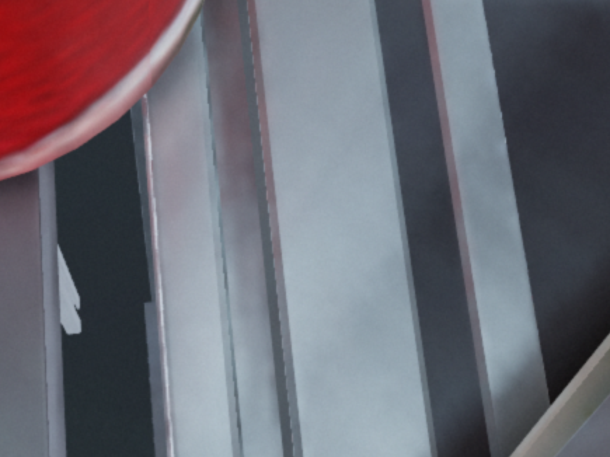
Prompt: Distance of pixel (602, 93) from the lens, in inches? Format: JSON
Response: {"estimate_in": 8.1}

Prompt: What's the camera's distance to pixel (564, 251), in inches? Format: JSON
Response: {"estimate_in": 7.7}

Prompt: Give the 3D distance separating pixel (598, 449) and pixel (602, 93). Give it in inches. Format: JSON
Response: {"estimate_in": 3.0}

